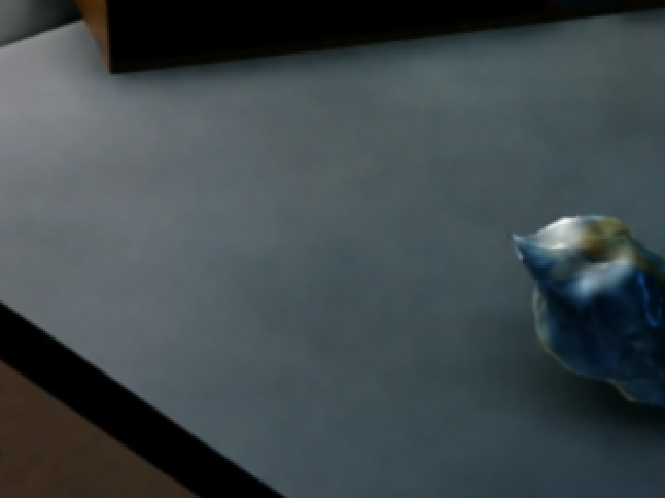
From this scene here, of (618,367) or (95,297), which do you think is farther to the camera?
(95,297)

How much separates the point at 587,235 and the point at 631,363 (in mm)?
34

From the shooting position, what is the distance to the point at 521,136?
56.8cm

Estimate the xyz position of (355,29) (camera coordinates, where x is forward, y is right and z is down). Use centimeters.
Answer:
(62.6, 0.8, -8.0)

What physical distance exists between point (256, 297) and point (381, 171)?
8.3 cm

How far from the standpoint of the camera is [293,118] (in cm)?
57.9

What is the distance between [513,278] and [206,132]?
5.15 inches

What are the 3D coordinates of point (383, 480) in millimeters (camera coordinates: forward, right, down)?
(411, 12, 55)

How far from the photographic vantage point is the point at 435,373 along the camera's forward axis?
1.475 feet

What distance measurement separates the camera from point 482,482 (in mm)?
410

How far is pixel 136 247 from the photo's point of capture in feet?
1.660

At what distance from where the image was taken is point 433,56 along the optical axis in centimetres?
62.2

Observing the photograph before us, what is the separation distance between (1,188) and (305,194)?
9.4 centimetres

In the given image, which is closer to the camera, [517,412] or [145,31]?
[517,412]

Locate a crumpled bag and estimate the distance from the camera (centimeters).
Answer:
(628, 330), 41.2 centimeters

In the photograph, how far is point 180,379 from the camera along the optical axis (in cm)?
44.8

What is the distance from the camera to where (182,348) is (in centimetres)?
46.0
